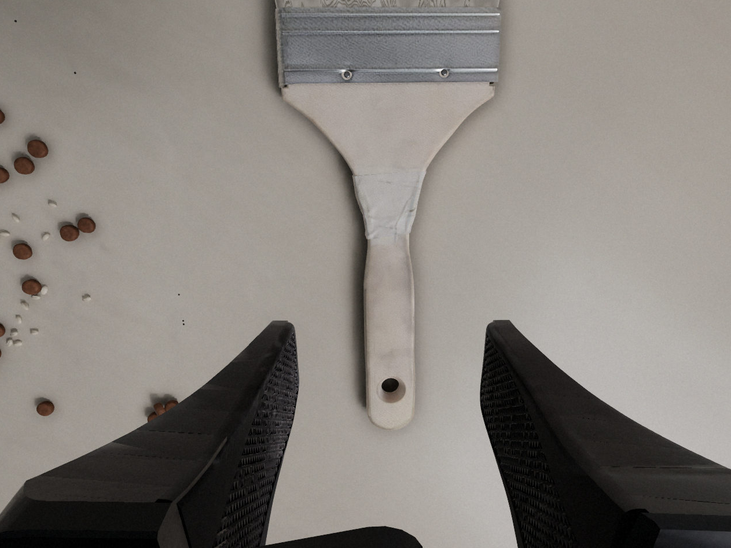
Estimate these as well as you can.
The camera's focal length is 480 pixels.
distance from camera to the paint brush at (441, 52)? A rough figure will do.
About 20 cm
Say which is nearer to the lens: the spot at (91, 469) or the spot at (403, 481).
The spot at (91, 469)
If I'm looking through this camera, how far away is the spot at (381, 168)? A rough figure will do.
About 21 cm
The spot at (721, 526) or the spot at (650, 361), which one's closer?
The spot at (721, 526)
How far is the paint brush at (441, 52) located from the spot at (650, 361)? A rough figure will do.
About 19 cm
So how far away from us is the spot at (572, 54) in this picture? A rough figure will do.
About 21 cm
